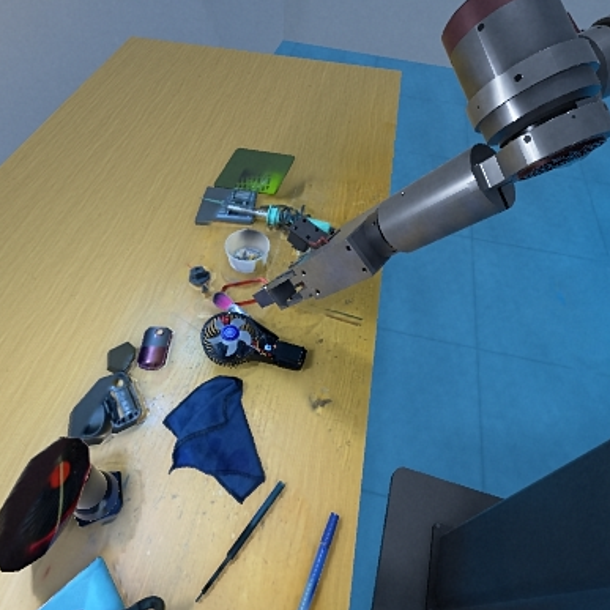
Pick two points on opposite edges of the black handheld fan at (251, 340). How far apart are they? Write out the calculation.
Physical span ~ 11.7 cm
Edges: (200, 338), (288, 342)
Span in pixels = sqrt((288 - 200)**2 + (342 - 338)**2) = 88 px
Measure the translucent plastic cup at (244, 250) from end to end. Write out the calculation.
Physical span ~ 6.6 cm
Edges: (225, 250), (267, 250)
Span in pixels = 267 - 225 = 42 px
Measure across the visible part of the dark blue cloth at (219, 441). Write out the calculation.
Physical span ~ 9.3 cm
Edges: (171, 454), (251, 434)
Span in pixels = sqrt((251 - 171)**2 + (454 - 434)**2) = 82 px
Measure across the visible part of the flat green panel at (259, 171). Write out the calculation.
Physical span ~ 11.4 cm
Edges: (225, 167), (284, 175)
Span in pixels = sqrt((284 - 225)**2 + (175 - 167)**2) = 60 px
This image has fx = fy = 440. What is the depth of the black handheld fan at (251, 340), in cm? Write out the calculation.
Distance = focal length * physical span / span in pixels = 440 * 11.7 / 88 = 58.5 cm
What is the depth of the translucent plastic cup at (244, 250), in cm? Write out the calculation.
Distance = focal length * physical span / span in pixels = 440 * 6.6 / 42 = 69.1 cm
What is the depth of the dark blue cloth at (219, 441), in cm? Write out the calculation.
Distance = focal length * physical span / span in pixels = 440 * 9.3 / 82 = 49.9 cm
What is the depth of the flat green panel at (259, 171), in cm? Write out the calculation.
Distance = focal length * physical span / span in pixels = 440 * 11.4 / 60 = 83.6 cm
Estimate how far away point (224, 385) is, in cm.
55.9
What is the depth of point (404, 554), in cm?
106.6
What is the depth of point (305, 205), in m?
0.771
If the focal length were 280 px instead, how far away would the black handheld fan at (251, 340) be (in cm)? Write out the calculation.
Distance = focal length * physical span / span in pixels = 280 * 11.7 / 88 = 37.2 cm
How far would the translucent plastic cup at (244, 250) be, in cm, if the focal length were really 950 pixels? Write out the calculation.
Distance = focal length * physical span / span in pixels = 950 * 6.6 / 42 = 149.3 cm
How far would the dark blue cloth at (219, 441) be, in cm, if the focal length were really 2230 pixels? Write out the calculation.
Distance = focal length * physical span / span in pixels = 2230 * 9.3 / 82 = 252.9 cm
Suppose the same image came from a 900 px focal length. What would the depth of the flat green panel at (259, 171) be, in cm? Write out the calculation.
Distance = focal length * physical span / span in pixels = 900 * 11.4 / 60 = 171.0 cm
